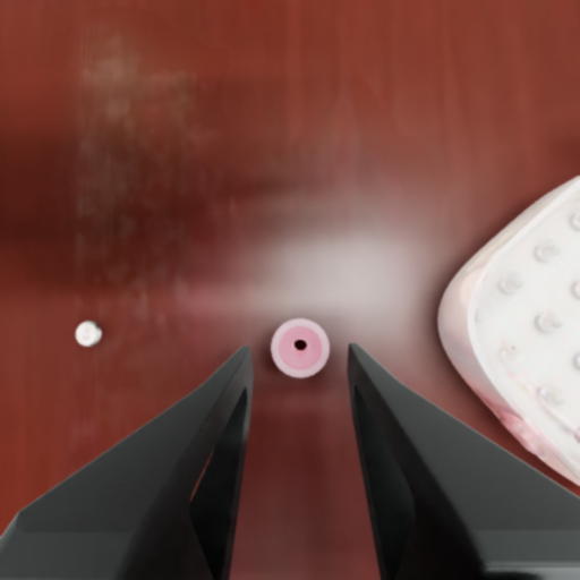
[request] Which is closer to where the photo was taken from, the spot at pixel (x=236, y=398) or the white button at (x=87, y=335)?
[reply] The spot at pixel (x=236, y=398), it seems.
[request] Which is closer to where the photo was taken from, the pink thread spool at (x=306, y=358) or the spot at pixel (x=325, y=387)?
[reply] The pink thread spool at (x=306, y=358), it seems.
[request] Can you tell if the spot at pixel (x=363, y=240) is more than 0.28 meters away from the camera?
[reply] No
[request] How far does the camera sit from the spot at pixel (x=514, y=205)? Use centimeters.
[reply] About 15.1 centimeters from the camera.
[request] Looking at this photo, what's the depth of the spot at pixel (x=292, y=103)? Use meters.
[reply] Its depth is about 0.162 meters.
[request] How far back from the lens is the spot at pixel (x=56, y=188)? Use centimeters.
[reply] 16.3 centimeters, roughly.
